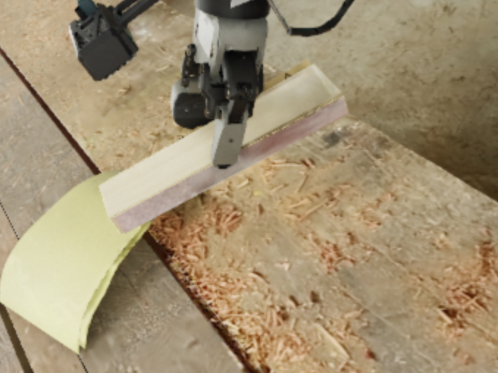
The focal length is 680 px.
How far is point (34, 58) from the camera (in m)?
1.11
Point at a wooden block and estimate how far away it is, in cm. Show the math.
Pixel: (163, 187)
Edges: (105, 207), (333, 83)
Apparent size = √((333 - 105)² + (207 - 83)²) = 260 px
Physical size ≈ 21.4 cm
Depth = focal length × physical size / apparent size = 680 × 21.4 / 260 = 56.0 cm
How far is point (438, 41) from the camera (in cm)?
183.4
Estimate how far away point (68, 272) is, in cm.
67.4
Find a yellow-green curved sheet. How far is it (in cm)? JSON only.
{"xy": [72, 281], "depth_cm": 66.4}
